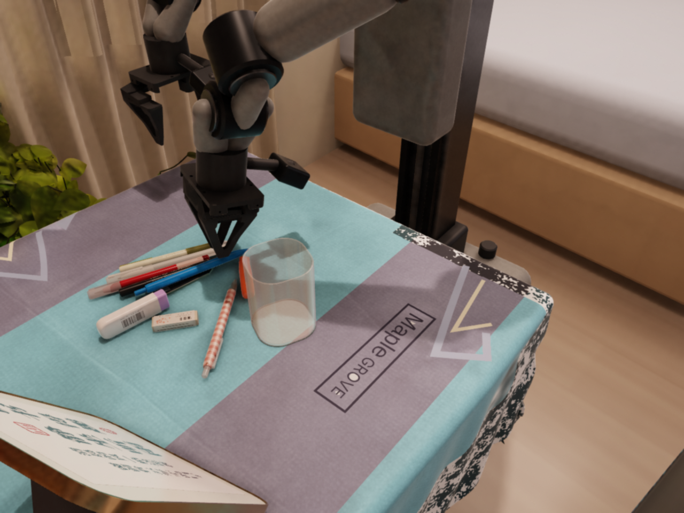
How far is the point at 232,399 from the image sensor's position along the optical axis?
551mm

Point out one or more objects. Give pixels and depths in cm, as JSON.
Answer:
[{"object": "pink checkered pen", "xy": [216, 337], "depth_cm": 59.9}, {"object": "white pen", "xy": [172, 261], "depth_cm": 69.8}, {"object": "clear plastic pen cup", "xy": [273, 322], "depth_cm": 57.7}, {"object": "small white patterned eraser", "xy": [189, 316], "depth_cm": 62.5}]

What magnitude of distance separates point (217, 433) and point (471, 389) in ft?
0.848

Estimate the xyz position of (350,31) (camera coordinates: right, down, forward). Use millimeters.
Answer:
(29, -737, 1783)

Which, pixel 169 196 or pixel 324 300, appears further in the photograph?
pixel 169 196

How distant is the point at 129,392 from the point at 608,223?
4.198ft

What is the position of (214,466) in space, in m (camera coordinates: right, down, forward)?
(-0.117, 0.192, 0.495)

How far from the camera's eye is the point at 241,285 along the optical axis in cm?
66.5

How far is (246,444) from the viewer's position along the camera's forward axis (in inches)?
20.17

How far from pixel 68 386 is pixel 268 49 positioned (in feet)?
1.290

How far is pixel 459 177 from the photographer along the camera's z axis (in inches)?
44.59

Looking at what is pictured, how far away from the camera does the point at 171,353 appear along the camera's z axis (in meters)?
0.596

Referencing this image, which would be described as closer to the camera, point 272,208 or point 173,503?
point 173,503

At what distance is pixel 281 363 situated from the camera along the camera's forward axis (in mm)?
586

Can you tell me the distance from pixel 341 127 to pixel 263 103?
4.957 ft

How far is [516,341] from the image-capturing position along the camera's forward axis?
2.015 feet

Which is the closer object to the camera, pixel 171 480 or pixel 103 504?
pixel 103 504

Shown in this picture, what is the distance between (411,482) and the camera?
0.498 m
